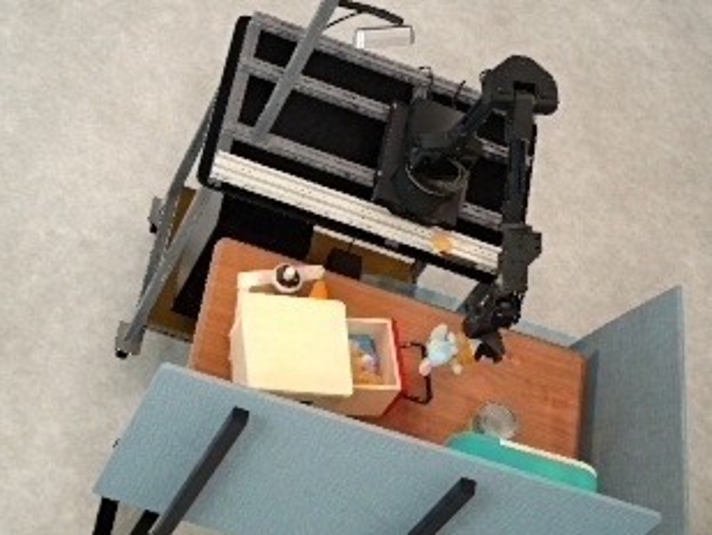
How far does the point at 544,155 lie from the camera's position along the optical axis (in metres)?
3.907

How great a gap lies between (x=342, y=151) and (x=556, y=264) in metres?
0.993

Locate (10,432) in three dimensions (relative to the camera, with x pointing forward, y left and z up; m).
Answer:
(3.157, 0.600, -0.286)

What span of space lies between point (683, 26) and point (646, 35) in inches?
4.44

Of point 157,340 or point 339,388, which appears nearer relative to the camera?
point 339,388

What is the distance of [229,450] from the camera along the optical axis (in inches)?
94.46

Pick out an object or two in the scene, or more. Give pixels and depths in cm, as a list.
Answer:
- drawer (390, 390): 258.3 cm

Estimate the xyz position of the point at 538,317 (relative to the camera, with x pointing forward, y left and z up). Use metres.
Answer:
(3.683, -0.364, -0.099)

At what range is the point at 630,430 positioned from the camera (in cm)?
271.7

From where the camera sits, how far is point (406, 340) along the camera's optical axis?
273.7 centimetres

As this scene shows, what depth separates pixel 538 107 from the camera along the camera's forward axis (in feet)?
8.241

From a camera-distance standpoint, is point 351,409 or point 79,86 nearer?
point 351,409

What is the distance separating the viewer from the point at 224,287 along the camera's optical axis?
8.768 feet

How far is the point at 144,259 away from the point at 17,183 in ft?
0.912

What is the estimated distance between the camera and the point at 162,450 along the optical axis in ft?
7.961

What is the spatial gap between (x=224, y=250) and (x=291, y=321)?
0.207 metres

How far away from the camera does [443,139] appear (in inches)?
106.56

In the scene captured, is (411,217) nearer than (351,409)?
No
